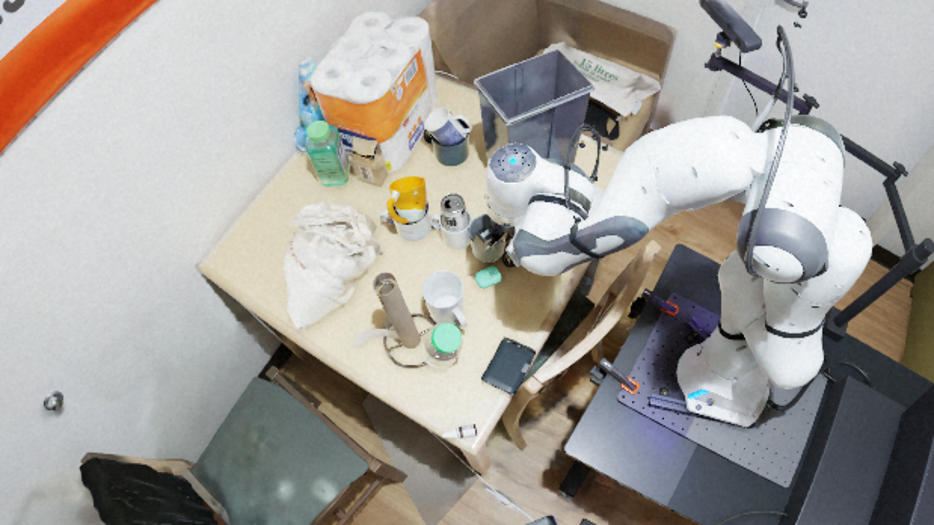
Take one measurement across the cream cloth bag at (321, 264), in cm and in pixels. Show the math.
Actual size ≈ 18.9 cm
Opposite edges: (291, 241), (354, 289)
Size in pixels = √((354 - 291)² + (289 - 241)²) = 79 px
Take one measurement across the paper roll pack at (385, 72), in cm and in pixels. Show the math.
Actual size ≈ 39.2 cm
Opposite edges: (344, 144), (418, 16)
Size in pixels = √((418 - 344)² + (144 - 16)²) = 148 px
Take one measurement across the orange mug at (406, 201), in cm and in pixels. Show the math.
Actual size ≈ 11.7 cm
Opposite edges: (406, 176), (406, 223)
Size in pixels = 223 - 176 = 47 px
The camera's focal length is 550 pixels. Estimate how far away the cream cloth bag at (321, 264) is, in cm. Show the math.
Depth = focal length · actual size / size in pixels = 550 · 18.9 / 79 = 131.6 cm
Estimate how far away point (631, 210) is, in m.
0.674
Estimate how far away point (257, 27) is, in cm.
117.4
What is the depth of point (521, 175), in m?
0.810
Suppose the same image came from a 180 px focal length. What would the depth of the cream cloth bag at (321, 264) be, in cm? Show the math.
Depth = focal length · actual size / size in pixels = 180 · 18.9 / 79 = 43.1 cm
